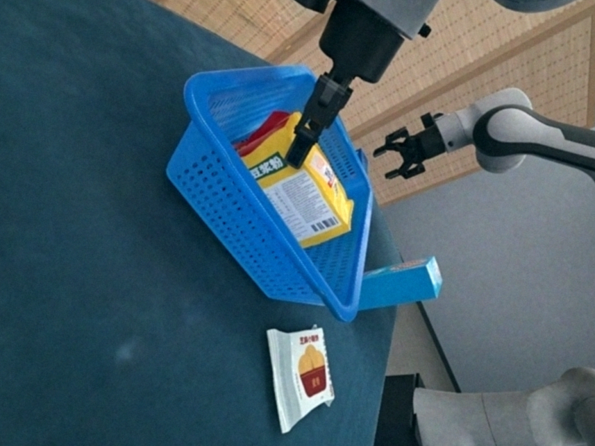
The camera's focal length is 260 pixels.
How far is the blue basket @ (234, 112) from me, looking through this camera?
A) 5.6in B) 11.6in
B) 11.6in

What's the distance to the light blue box @ (383, 289) from the camera position?
A) 17.2in B) 33.5in C) 65.3in D) 127.3in
A) 17.2in

Estimate depth: the white snack packet @ (305, 362).
A) 11.8in B) 8.0in
A) 11.8in

how much deeper in the frame is the spot at (234, 23) than the spot at (507, 154)
A) 37.7in B) 22.3in C) 7.8in D) 13.2in
B) 22.3in

Find the real distance, not the image one, between the white snack packet @ (305, 362) and the blue basket @ (234, 112).
A) 11.7in B) 3.1in C) 6.0in
A) 11.7in

between the spot at (305, 44) and the spot at (313, 157) which is further from camera
A) the spot at (305, 44) B) the spot at (313, 157)
A) the spot at (305, 44)

Please tell me the depth of the spot at (250, 358) as seen from the camera.
A) 5.0in B) 11.0in
B) 11.0in

